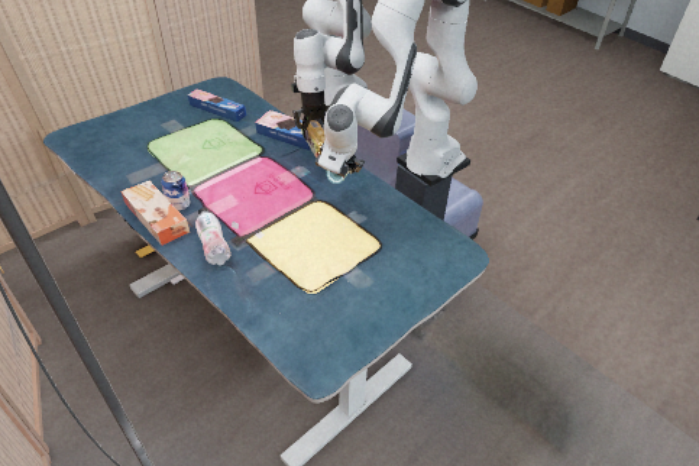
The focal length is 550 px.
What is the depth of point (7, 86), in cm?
196.6
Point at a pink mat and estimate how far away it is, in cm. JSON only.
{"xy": [249, 194], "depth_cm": 171.7}
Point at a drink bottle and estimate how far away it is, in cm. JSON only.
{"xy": [213, 229], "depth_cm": 151.3}
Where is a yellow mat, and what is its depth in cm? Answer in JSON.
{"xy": [311, 261], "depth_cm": 154.3}
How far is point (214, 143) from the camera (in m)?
1.886
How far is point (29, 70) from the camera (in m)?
1.985
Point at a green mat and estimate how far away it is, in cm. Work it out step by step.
Location: (183, 155)
Edge pixels: (149, 153), (264, 148)
Apparent span = √((264 - 149)² + (153 - 148)²) = 115 px
Physical span ≈ 36.7 cm
Distance from the camera = focal length · physical span / apparent span = 550 · 36.7 / 115 = 175.5 cm
